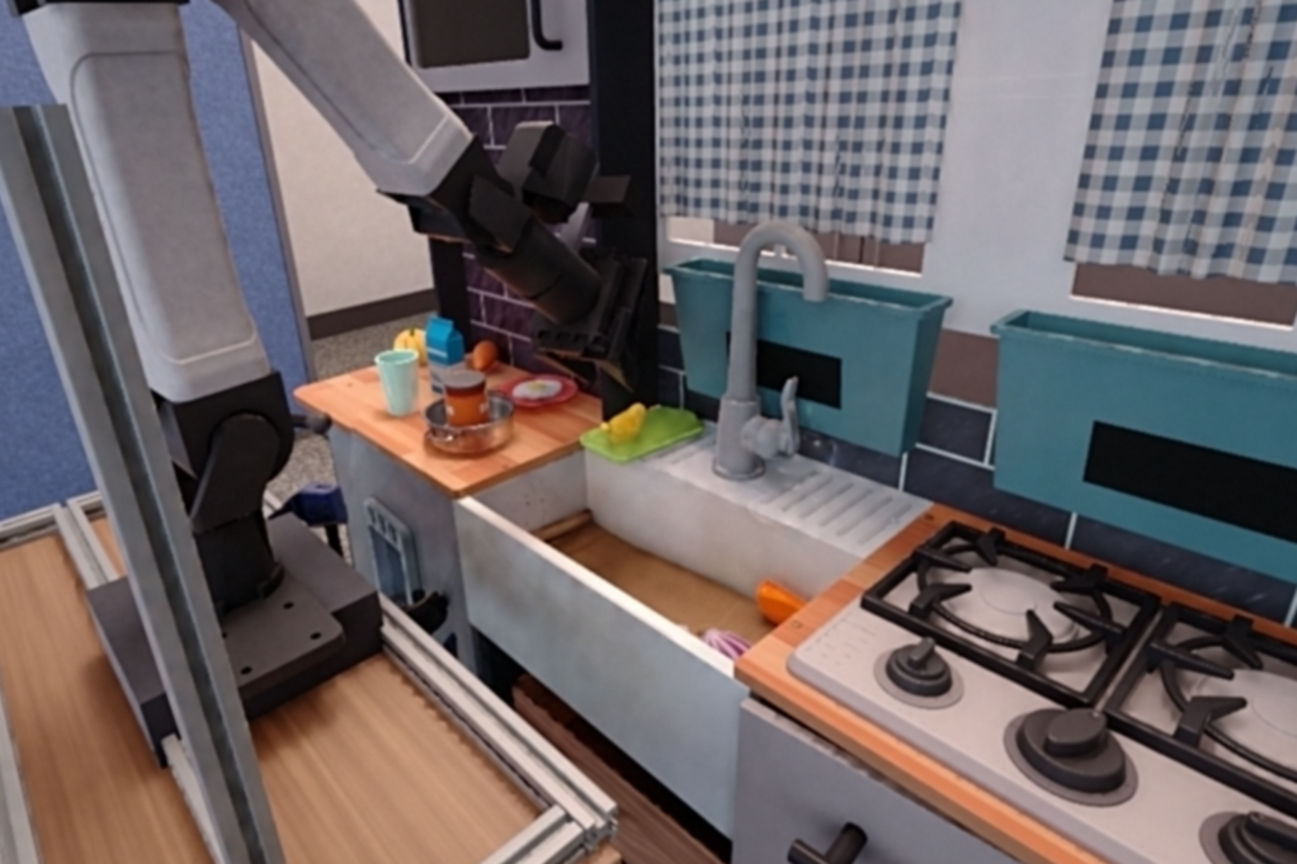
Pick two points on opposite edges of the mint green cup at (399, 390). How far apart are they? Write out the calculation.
Physical size ~ 7.7 cm
Edges: (395, 351), (403, 415)
Apparent size = sqrt((403 - 395)**2 + (415 - 351)**2) = 64 px
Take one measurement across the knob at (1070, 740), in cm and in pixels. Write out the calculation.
Physical size ~ 4.0 cm
Edges: (1069, 790), (1072, 709)
Apparent size = sqrt((1072 - 1069)**2 + (790 - 709)**2) = 81 px
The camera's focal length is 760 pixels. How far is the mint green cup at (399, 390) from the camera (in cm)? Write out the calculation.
Depth = focal length * physical size / apparent size = 760 * 7.7 / 64 = 91.4 cm
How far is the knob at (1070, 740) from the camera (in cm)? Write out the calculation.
Depth = focal length * physical size / apparent size = 760 * 4.0 / 81 = 37.5 cm
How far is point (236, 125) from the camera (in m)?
1.79
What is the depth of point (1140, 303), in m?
1.37
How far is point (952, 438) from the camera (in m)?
0.62
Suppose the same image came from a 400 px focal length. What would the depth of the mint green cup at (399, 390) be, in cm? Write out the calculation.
Depth = focal length * physical size / apparent size = 400 * 7.7 / 64 = 48.1 cm
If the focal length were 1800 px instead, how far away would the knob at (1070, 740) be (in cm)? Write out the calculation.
Depth = focal length * physical size / apparent size = 1800 * 4.0 / 81 = 88.9 cm
